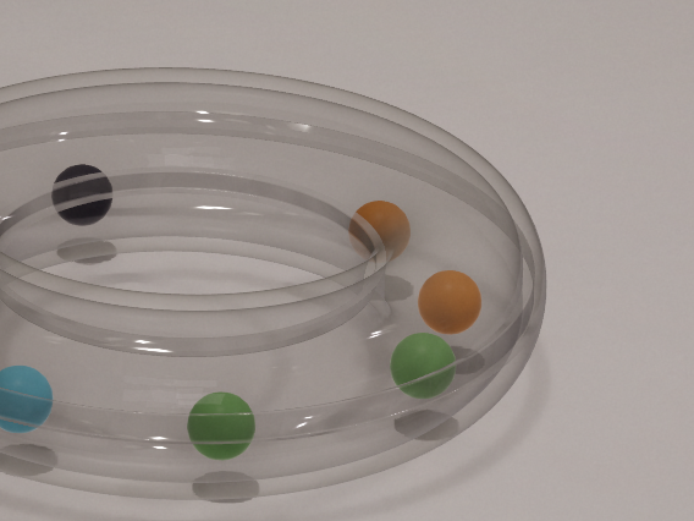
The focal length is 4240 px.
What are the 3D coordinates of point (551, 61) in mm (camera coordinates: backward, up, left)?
(-586, 27, -28)

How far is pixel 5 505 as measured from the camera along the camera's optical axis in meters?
0.465

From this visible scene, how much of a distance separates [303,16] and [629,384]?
0.384 feet

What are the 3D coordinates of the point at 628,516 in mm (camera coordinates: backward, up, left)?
(-469, -28, -31)

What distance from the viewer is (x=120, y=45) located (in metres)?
0.585

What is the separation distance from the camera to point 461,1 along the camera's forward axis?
605 mm

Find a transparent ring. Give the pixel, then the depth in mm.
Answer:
[383, 338], 462 mm

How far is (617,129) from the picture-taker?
0.566 metres

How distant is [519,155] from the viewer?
21.92 inches

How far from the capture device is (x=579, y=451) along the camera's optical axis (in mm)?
482

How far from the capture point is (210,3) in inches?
23.63

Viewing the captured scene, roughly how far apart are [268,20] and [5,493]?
5.63 inches

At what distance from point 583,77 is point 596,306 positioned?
7.1cm

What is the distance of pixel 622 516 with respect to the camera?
0.469 meters
